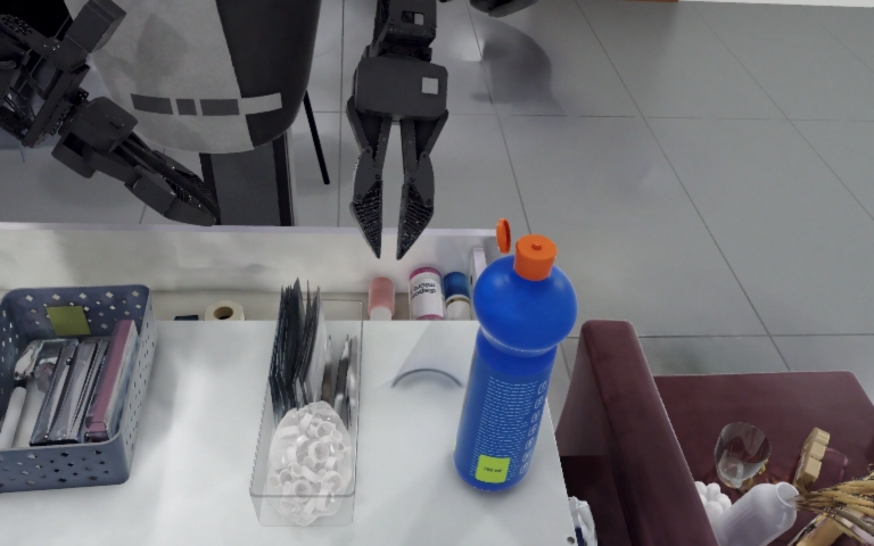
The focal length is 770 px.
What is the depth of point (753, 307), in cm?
237.9
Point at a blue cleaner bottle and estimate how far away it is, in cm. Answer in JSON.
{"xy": [503, 441], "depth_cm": 64.5}
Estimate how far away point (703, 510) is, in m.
1.031
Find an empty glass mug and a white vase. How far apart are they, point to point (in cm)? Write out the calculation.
Empty glass mug: at (739, 460), depth ≈ 128.7 cm
White vase: at (775, 515), depth ≈ 112.2 cm
Difference in the image plane ≈ 4.2 cm
Depth difference = 128.7 - 112.2 = 16.5 cm
Total distance = sqrt(difference in the image plane^2 + depth difference^2) = sqrt(4.2^2 + 16.5^2) = 17.0 cm
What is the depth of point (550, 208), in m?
2.706
